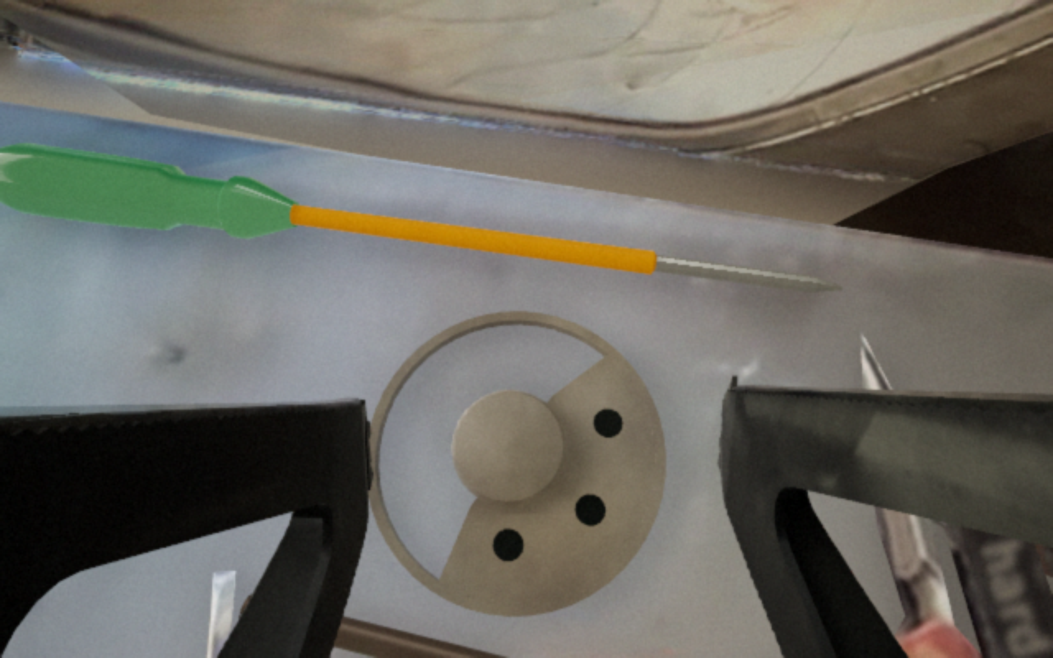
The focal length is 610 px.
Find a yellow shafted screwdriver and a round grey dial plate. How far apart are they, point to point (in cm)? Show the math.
Yellow shafted screwdriver: pixel (265, 213), depth ≈ 19.3 cm
Round grey dial plate: pixel (593, 443), depth ≈ 18.0 cm
Difference in the image plane ≈ 12.4 cm
Depth difference = 19.3 − 18.0 = 1.3 cm
Straight-line distance = √(difference in the image plane² + depth difference²) = √(12.4² + 1.3²) = 12.5 cm
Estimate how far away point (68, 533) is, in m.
0.030
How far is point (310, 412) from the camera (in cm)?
5.9
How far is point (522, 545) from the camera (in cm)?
17.1
